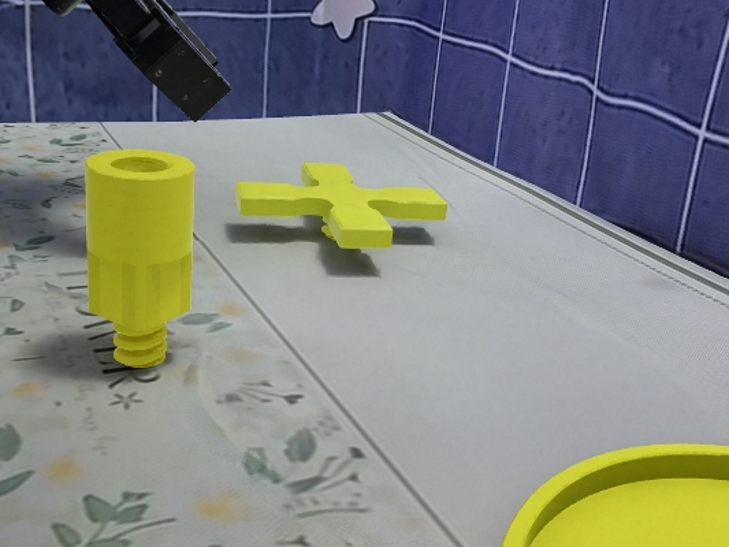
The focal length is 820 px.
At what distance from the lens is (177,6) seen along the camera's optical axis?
722mm

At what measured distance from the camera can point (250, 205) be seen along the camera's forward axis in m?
0.483

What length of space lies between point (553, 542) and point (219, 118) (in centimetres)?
61.5

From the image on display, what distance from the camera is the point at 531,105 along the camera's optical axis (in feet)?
2.178

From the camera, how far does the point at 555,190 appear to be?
2.150 feet

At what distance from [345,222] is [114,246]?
16.8 centimetres

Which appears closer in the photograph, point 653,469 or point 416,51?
point 653,469

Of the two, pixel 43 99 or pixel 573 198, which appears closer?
pixel 573 198

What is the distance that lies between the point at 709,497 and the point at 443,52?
55.4 cm

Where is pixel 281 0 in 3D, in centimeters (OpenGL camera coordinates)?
(-7.9, 25.7, -77.5)

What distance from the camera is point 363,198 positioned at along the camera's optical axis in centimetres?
50.4

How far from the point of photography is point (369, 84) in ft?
2.782

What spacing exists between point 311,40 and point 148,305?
21.37 inches

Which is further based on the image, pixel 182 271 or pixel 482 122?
pixel 482 122

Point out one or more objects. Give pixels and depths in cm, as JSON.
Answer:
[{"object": "yellow threaded column", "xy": [140, 297], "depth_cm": 32.2}]

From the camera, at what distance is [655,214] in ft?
1.829

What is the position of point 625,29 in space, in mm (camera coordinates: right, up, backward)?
(177, 165, -552)

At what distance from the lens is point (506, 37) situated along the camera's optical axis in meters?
0.676
